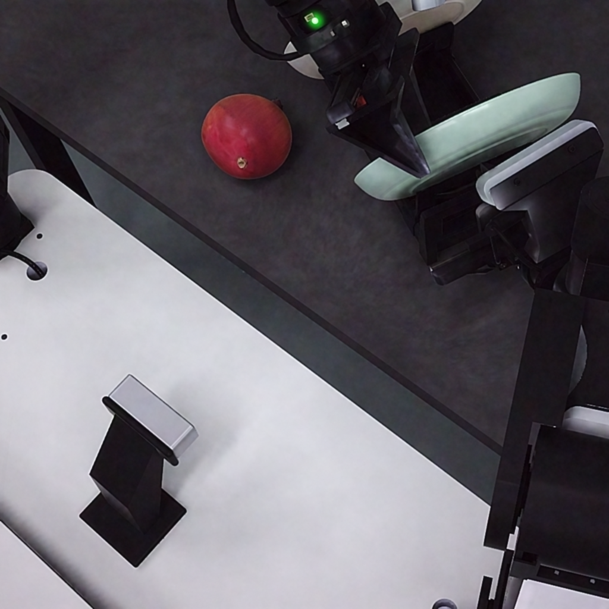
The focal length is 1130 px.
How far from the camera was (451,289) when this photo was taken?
0.965m

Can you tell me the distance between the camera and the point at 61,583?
2.811 feet

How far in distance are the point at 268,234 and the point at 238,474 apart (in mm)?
223

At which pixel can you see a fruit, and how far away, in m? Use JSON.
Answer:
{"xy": [242, 129], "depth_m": 0.974}

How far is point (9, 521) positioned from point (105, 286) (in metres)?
0.221

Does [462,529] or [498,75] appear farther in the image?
[498,75]

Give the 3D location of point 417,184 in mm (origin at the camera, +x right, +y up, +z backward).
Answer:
(89, 95, -890)

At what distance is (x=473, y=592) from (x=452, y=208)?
301 mm

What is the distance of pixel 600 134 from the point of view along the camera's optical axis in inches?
40.04

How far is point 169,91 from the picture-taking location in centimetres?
109.4

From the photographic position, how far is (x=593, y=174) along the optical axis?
0.778 meters

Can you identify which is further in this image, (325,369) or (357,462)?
(325,369)

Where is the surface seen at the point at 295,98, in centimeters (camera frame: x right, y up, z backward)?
(-0.8, 19.6, -107.3)

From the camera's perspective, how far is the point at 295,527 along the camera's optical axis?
0.890 m

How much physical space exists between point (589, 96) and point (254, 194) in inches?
12.61

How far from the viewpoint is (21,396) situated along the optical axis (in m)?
0.968

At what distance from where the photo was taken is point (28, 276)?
1029mm

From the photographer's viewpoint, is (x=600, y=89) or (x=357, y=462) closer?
(x=357, y=462)
